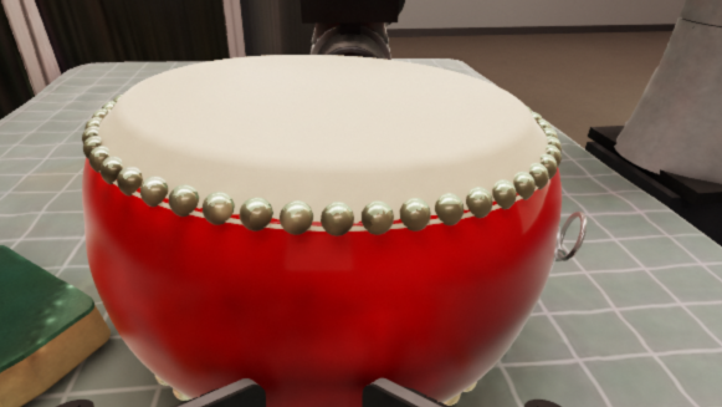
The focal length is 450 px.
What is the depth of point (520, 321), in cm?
18.8
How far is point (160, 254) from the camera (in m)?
0.15
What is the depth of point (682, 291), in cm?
32.0
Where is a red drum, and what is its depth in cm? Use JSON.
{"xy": [369, 223], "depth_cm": 13.9}
